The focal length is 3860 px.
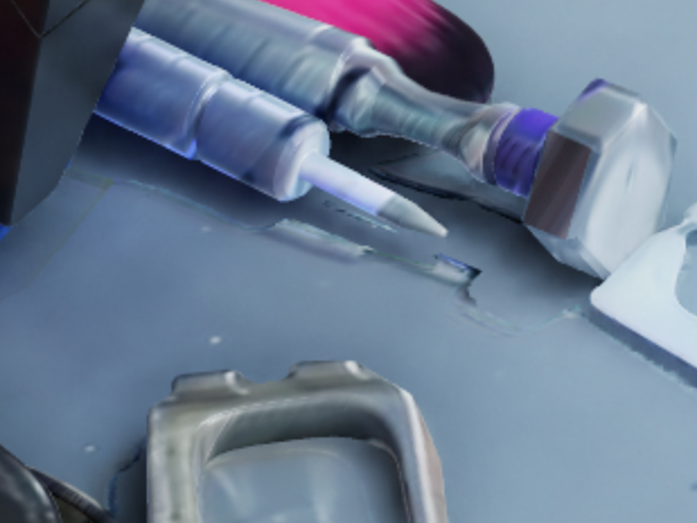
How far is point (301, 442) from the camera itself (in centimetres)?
41.1

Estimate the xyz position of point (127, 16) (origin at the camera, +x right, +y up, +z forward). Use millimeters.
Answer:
(-24, 27, 428)

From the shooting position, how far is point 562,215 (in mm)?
422

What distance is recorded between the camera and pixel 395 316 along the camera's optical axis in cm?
42.9

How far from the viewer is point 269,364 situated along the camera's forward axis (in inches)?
16.72

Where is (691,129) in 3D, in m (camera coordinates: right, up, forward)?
(0.040, 0.015, 0.450)

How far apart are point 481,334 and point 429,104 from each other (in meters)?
0.03

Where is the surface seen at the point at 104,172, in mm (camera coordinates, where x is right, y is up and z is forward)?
(-28, 10, 450)

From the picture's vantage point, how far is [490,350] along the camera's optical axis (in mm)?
424

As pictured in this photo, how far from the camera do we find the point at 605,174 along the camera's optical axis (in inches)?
16.60

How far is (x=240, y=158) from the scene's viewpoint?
44.0cm

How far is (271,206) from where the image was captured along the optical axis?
0.44m

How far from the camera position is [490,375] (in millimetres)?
421

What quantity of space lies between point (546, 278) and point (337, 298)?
0.077 feet
